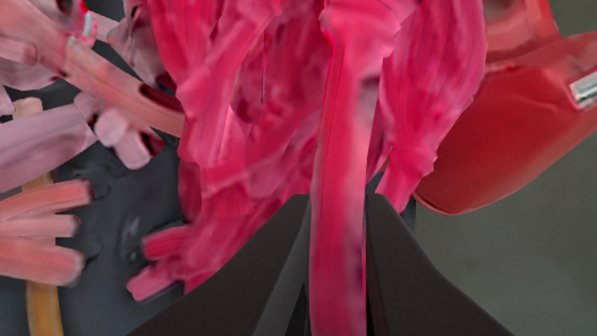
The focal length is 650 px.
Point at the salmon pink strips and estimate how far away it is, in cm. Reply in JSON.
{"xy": [16, 217], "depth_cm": 19.5}
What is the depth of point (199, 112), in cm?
17.2
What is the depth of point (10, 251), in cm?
18.9
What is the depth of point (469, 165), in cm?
21.5
